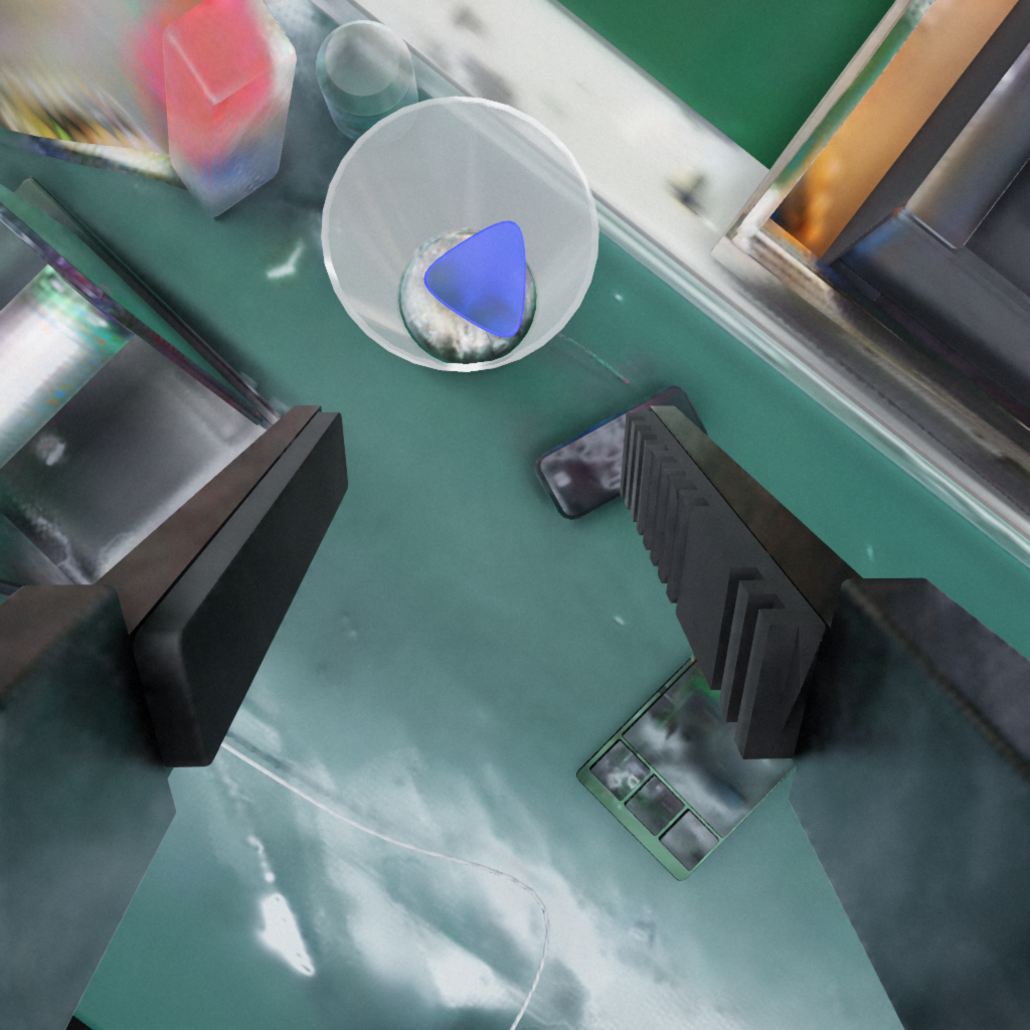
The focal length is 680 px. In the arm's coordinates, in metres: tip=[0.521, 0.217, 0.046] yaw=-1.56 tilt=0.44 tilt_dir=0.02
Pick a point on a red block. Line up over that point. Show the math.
Red block: at (247, 56)
Spot straight below the gripper: (489, 495)
Error right in the picture: about -0.066 m
Error up in the picture: about 0.117 m
Picture right, in the arm's axes = (cos(yaw), sin(yaw)) = (cos(-1.56), sin(-1.56)) = (0.011, -1.000)
Picture up, in the arm's axes = (-sin(yaw), cos(yaw)) = (1.000, 0.011)
Move = error right * picture right + error up * picture up = -0.066 * (0.011, -1.000) + 0.117 * (1.000, 0.011) = (0.116, 0.067) m
Goal = tip + move = (0.521, 0.217) + (0.116, 0.067) = (0.637, 0.284) m
Distance to move = sqrt(0.116^2 + 0.067^2) = 0.134 m
Lined up to begin with (within 0.02 m)? 0.134 >= 0.02, so no
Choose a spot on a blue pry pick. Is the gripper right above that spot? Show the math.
Blue pry pick: at (487, 282)
Spot straight below the gripper: (489, 495)
Error right in the picture: about 0.000 m
Error up in the picture: about 0.073 m
Picture right, in the arm's axes = (cos(yaw), sin(yaw)) = (cos(-1.56), sin(-1.56)) = (0.011, -1.000)
Picture up, in the arm's axes = (-sin(yaw), cos(yaw)) = (1.000, 0.011)
Move = error right * picture right + error up * picture up = 0.000 * (0.011, -1.000) + 0.073 * (1.000, 0.011) = (0.073, 0.001) m
Goal = tip + move = (0.521, 0.217) + (0.073, 0.001) = (0.594, 0.218) m
Distance to move = sqrt(0.073^2 + 0.001^2) = 0.073 m
Lined up (within 0.02 m)? 0.073 >= 0.02, so no
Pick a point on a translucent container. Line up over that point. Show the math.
Translucent container: at (506, 172)
Spot straight below the gripper: (489, 495)
Error right in the picture: about 0.005 m
Error up in the picture: about 0.099 m
Picture right, in the arm's axes = (cos(yaw), sin(yaw)) = (cos(-1.56), sin(-1.56)) = (0.011, -1.000)
Picture up, in the arm's axes = (-sin(yaw), cos(yaw)) = (1.000, 0.011)
Move = error right * picture right + error up * picture up = 0.005 * (0.011, -1.000) + 0.099 * (1.000, 0.011) = (0.099, -0.004) m
Goal = tip + move = (0.521, 0.217) + (0.099, -0.004) = (0.620, 0.213) m
Distance to move = sqrt(0.099^2 + (-0.004)^2) = 0.099 m
Lined up to begin with (within 0.02 m)? 0.099 >= 0.02, so no
